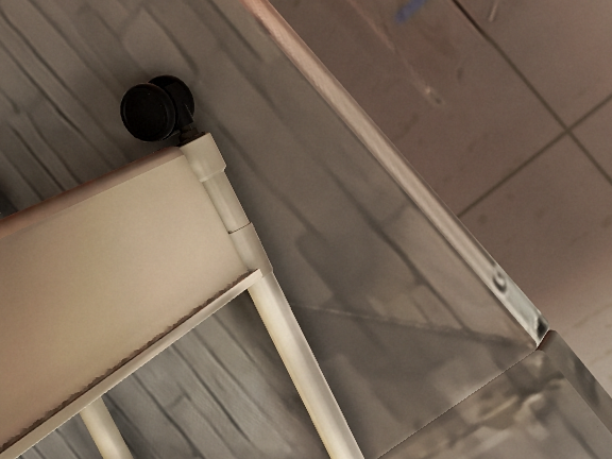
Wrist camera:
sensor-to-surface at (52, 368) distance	36.9 cm.
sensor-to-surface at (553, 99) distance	88.7 cm.
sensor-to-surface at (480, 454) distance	48.6 cm.
